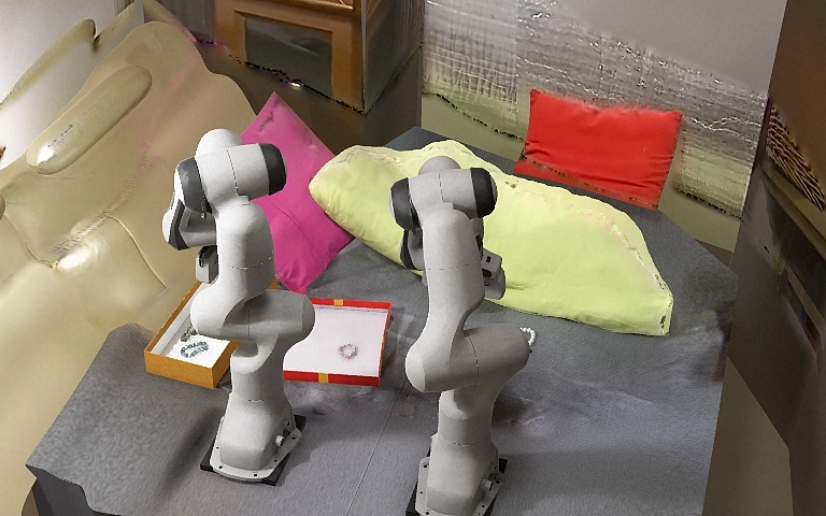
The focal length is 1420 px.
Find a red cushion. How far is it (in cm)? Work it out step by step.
Position in the image: (603, 149)
Edges: (529, 124), (672, 161)
Size in pixels = sqrt((672 - 529)**2 + (161 - 124)**2) = 148 px
Real size ~ 41.2 cm
Distance from the camera = focal length * real size / size in pixels = 1420 * 41.2 / 148 = 395.3 cm
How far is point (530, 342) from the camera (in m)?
3.394
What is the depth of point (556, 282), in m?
3.524
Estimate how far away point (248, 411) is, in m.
3.034
